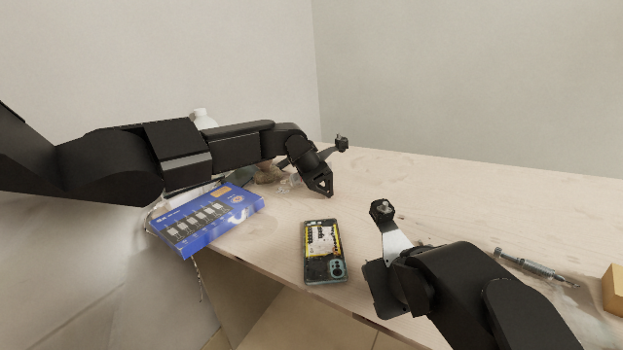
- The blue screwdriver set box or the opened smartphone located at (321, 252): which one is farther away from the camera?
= blue screwdriver set box
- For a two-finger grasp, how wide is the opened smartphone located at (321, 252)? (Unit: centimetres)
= 7.3
